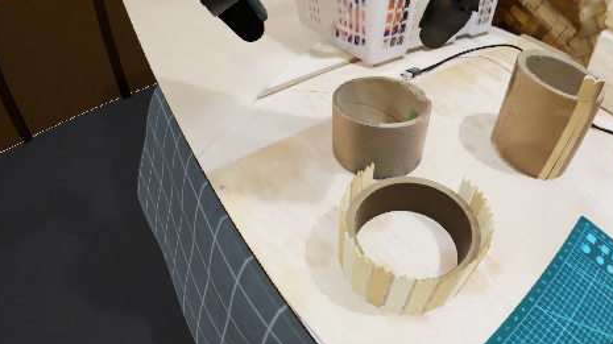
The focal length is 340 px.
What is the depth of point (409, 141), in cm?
26.8
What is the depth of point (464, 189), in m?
0.225
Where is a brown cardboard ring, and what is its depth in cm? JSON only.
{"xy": [406, 194], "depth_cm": 24.9}
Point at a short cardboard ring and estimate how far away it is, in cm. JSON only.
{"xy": [379, 135], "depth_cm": 26.0}
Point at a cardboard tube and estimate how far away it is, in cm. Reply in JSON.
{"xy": [522, 135], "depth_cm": 27.4}
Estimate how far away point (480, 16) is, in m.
0.545
